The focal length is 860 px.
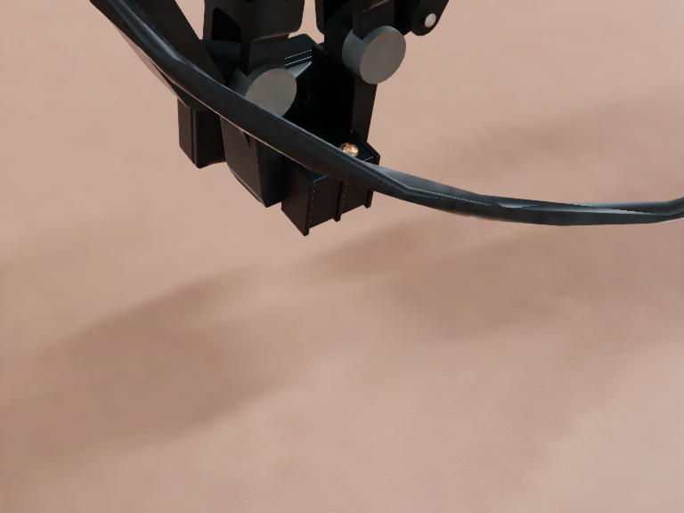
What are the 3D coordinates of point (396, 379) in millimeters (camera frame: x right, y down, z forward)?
(20, 45, 313)

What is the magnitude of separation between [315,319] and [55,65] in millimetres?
216

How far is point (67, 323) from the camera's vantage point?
32.2 cm

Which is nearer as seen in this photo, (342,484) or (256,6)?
(256,6)

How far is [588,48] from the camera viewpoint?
489 millimetres

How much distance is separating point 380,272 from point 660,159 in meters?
0.163

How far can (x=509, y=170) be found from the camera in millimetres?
404

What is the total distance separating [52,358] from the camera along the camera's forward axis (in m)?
0.310

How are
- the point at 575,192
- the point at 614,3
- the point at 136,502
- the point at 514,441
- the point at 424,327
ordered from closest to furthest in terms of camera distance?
the point at 136,502 → the point at 514,441 → the point at 424,327 → the point at 575,192 → the point at 614,3

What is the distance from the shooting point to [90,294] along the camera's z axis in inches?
13.11

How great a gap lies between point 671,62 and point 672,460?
0.882 feet

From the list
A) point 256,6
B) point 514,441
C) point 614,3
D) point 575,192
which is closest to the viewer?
point 256,6

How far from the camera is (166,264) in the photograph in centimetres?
34.7

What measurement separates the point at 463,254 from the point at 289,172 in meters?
0.123

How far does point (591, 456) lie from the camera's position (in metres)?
0.295

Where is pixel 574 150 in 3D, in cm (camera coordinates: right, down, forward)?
(11.4, -5.2, 41.9)

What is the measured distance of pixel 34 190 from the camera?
1.226 feet

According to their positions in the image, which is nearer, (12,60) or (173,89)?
(173,89)

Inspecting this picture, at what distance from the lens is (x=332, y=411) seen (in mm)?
301

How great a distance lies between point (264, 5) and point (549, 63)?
294 mm

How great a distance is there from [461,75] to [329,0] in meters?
0.212

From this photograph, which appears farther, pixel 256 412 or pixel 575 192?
pixel 575 192

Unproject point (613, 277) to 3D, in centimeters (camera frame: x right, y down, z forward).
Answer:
(11.3, 0.9, 35.8)
